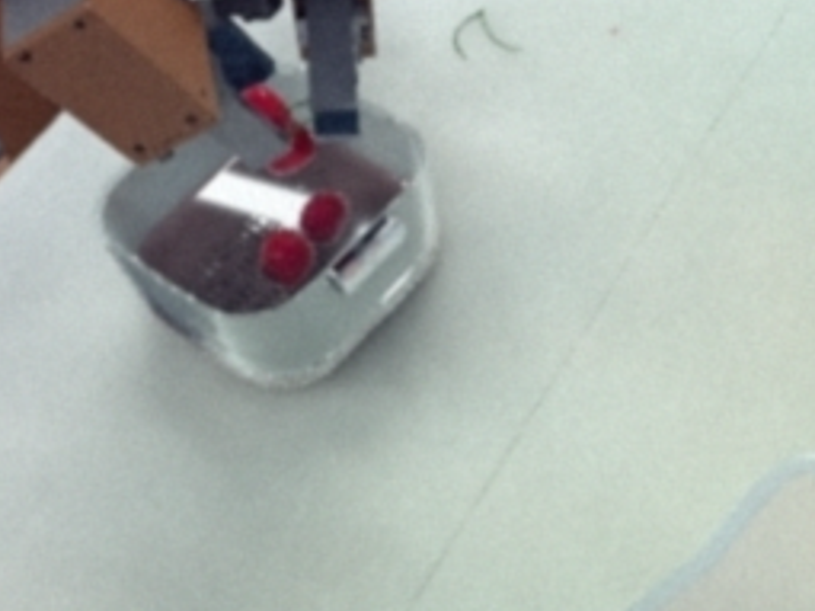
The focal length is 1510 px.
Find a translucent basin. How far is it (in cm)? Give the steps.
Location: (215, 273)
Opposite edges: (140, 295), (434, 211)
Size in pixels = √((434 − 140)² + (295 − 211)²) = 306 px
Real size ≈ 16.2 cm
Distance from the camera = focal length × real size ÷ size in pixels = 1510 × 16.2 ÷ 306 = 79.9 cm
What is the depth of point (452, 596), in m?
0.70
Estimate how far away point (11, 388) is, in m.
0.83
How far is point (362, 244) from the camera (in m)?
0.76
